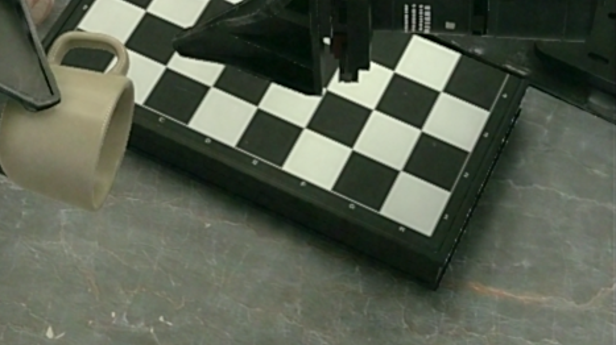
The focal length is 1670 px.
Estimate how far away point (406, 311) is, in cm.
108.9
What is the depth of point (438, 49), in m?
1.17
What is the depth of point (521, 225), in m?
1.13
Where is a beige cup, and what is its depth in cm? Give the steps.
Location: (65, 154)
Opposite edges: (42, 195), (96, 32)
Span in the image = sqrt((96 - 42)^2 + (195 - 32)^2) = 172 px
Real span: about 8.5 cm
Depth = focal length * real span / span in the image = 1670 * 8.5 / 172 = 82.5 cm
